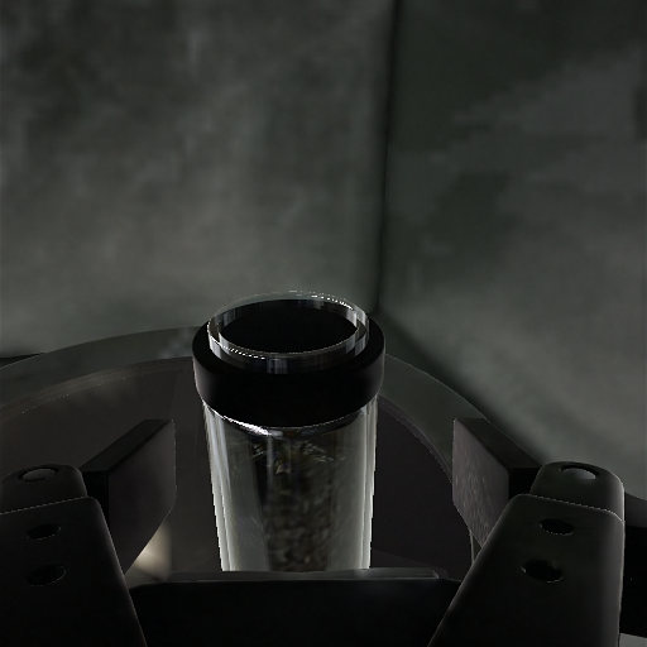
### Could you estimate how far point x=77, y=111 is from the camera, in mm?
284 millimeters.

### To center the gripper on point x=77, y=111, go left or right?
Left.

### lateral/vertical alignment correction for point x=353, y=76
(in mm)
21 millimeters right, 172 millimeters up.

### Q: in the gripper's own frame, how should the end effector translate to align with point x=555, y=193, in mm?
96 millimeters right, 79 millimeters up.

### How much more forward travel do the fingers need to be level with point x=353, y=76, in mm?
204 millimeters.

